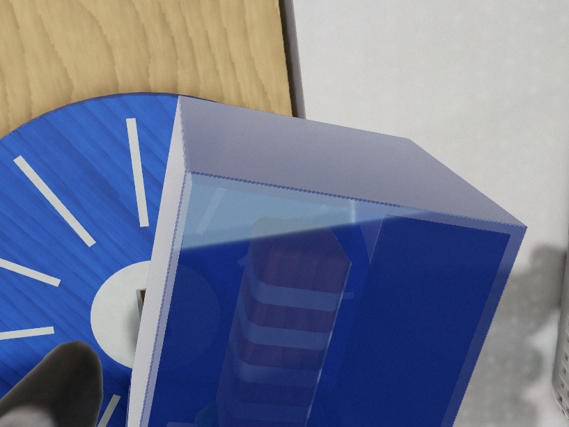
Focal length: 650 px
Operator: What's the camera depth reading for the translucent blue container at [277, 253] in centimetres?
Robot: 9.9cm.
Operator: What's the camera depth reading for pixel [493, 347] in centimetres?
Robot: 18.9cm.
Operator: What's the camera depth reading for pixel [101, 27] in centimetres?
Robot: 13.9cm.
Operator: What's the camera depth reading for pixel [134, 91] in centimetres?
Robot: 14.5cm.
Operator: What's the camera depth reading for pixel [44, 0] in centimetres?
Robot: 13.5cm.
